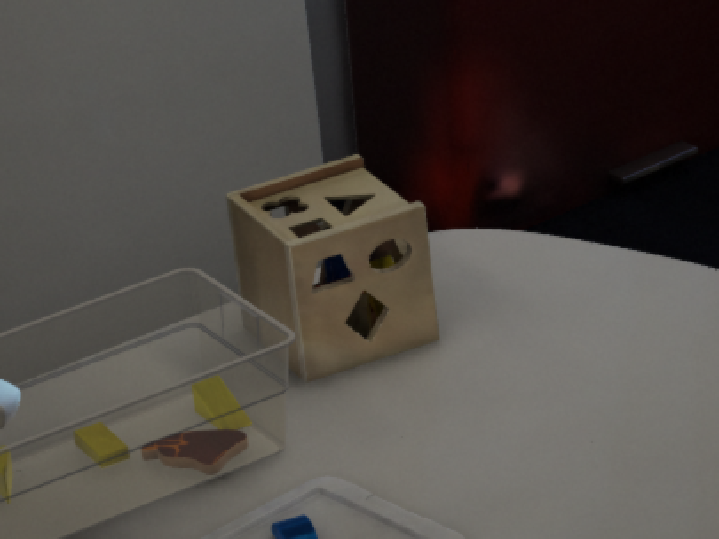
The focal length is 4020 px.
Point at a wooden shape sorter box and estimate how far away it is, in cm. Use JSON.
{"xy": [270, 281], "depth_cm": 373.5}
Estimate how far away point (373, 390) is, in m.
3.70
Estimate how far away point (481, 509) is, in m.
3.48
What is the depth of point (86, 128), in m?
5.05
